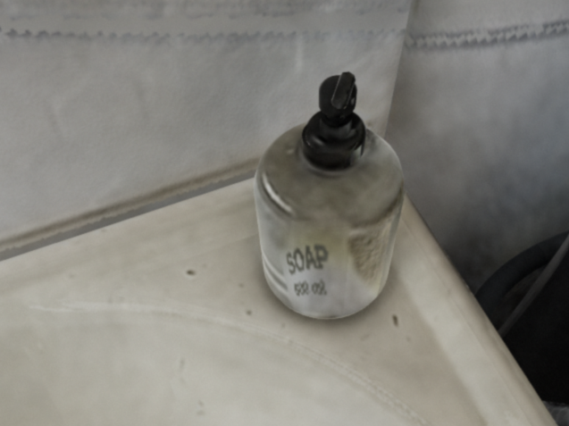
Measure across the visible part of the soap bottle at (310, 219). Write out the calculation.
Real size ≈ 7.1 cm
Endpoints: (256, 214), (397, 229)
Apparent size = √((397 - 256)² + (229 - 214)²) = 142 px
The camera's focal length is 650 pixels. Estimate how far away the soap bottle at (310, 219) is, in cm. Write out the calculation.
Distance from the camera = focal length · real size / apparent size = 650 · 7.1 / 142 = 32.5 cm
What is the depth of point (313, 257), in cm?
32.0
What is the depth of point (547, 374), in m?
0.559
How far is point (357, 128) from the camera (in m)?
0.295
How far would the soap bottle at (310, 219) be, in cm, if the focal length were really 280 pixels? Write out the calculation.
Distance from the camera = focal length · real size / apparent size = 280 · 7.1 / 142 = 14.0 cm
